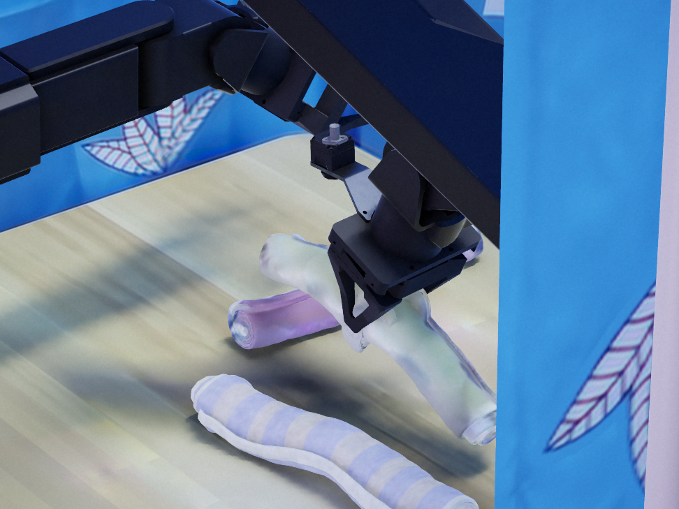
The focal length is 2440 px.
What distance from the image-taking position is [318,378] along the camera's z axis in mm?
1960

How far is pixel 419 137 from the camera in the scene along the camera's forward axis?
53.28 inches

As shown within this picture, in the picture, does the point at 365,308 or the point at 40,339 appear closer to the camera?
the point at 365,308

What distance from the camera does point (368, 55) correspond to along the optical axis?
131.6cm

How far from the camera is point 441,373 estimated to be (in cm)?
182.5

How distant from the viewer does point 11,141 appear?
1.800m

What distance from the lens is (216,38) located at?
191.8 cm

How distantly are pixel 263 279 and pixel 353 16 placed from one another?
0.822 metres

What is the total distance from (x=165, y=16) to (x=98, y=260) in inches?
12.89

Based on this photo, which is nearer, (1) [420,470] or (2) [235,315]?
(1) [420,470]

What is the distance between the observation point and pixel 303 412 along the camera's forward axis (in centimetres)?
184.0

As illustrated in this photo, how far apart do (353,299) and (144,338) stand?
0.238 m

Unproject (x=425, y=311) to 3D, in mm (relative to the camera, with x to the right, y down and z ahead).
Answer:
(66, 43, 1856)

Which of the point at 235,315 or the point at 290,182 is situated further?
the point at 290,182

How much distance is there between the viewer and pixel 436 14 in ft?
4.347

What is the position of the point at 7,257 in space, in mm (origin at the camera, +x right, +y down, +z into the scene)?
(-293, 3, 2152)

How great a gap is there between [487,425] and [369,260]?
153 mm
